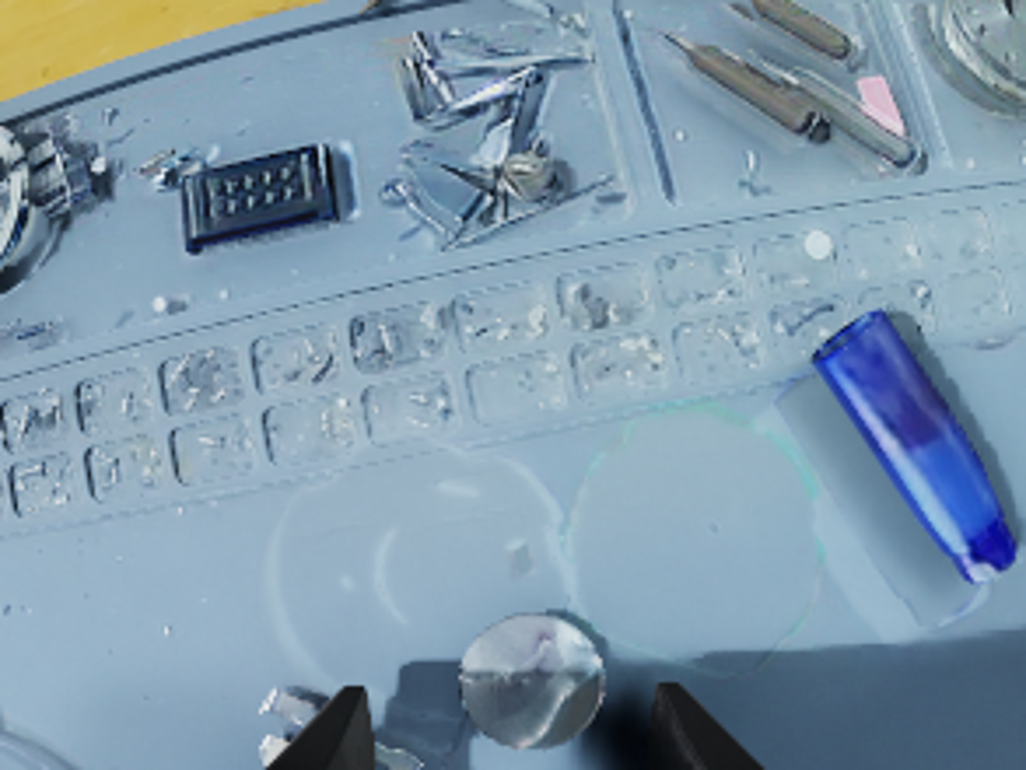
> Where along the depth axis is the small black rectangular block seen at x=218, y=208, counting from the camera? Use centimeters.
Approx. 11.3 cm
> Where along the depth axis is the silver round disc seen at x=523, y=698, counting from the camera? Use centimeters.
Approx. 11.1 cm
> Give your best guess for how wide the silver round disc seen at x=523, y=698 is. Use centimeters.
Approx. 2.0 cm
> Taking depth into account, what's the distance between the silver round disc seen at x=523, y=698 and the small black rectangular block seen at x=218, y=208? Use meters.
Approx. 0.082 m
